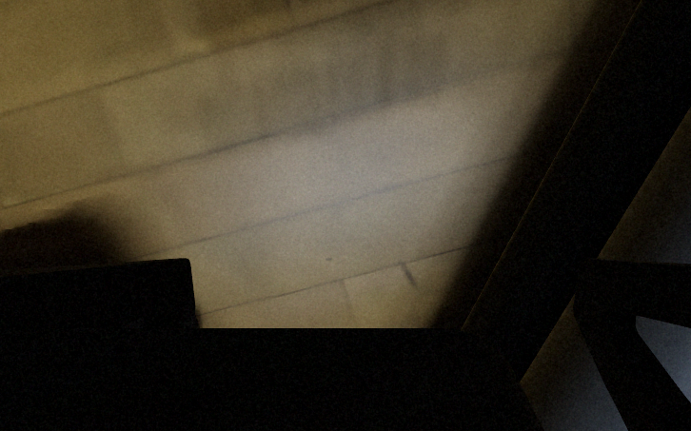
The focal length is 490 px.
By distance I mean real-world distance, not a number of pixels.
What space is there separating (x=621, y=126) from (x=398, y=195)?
0.508 feet

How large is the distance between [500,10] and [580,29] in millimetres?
56

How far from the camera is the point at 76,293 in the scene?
0.068 m

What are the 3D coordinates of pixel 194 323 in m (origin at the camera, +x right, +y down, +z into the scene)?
(-0.116, 0.084, 0.377)

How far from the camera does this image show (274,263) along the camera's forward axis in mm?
380

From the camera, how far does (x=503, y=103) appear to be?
1.119 feet

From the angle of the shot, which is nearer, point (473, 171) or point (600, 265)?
point (600, 265)

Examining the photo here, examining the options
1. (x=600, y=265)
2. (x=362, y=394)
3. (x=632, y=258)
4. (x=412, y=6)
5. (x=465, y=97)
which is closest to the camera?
(x=362, y=394)

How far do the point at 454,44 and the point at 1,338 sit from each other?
13.11 inches

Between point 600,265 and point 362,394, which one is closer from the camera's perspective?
point 362,394

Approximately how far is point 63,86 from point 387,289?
274 mm

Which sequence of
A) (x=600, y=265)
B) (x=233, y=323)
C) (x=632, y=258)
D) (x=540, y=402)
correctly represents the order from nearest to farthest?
(x=600, y=265) < (x=632, y=258) < (x=540, y=402) < (x=233, y=323)

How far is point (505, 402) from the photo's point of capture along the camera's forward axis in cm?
2.7

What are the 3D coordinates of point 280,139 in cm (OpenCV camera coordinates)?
(-4.6, -5.4, 34.6)

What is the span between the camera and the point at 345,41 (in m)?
0.325

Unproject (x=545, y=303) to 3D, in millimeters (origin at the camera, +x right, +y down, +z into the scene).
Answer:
(115, 51, 278)

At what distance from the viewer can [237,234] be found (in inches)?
14.59

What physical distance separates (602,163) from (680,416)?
0.655 feet

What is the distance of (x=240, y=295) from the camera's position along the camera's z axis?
1.276ft

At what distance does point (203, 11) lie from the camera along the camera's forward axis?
12.46 inches

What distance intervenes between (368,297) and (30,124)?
0.898 ft

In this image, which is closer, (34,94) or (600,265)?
(600,265)

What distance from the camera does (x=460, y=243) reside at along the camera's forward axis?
0.377 m
